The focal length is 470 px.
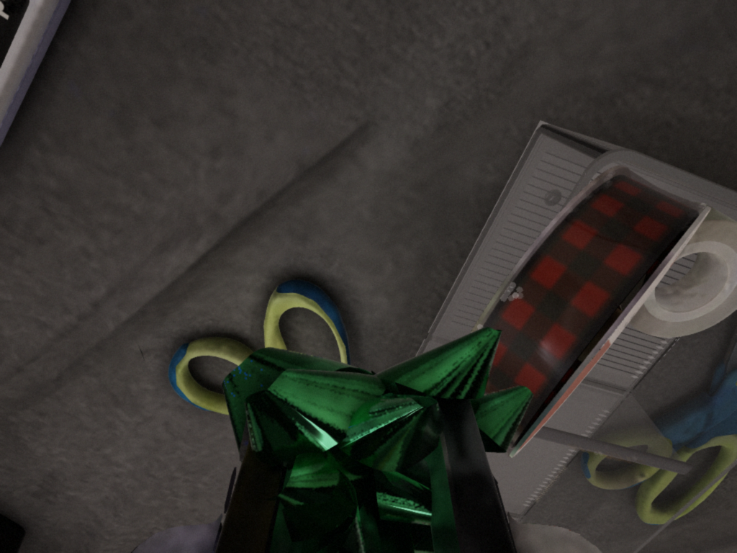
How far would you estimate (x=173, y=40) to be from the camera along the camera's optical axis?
15.9cm

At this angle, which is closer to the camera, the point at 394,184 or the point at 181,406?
the point at 394,184

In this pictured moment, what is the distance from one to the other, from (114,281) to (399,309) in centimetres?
12.5

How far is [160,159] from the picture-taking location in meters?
0.180

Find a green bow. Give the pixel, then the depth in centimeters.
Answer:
(380, 495), 8.1 centimeters

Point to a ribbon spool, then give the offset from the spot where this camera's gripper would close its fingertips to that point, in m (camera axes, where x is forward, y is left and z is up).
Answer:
[562,299], offset (0.027, -0.048, 0.022)

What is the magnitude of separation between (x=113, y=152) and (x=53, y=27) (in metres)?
0.042

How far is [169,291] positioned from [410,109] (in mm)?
121

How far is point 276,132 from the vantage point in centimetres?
17.3

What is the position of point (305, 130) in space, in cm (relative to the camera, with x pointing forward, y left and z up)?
(16.9, 2.3, 5.2)

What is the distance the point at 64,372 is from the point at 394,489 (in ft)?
0.692

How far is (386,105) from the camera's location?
170 mm

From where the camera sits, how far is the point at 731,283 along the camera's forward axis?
0.609 ft

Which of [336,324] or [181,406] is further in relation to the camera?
[181,406]

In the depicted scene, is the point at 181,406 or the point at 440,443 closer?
the point at 440,443

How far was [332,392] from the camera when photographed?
69 mm

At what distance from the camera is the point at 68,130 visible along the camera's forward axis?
173 mm

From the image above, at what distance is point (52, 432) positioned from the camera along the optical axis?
0.250m

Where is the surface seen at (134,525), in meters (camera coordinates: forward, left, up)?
(0.289, 0.143, -0.153)
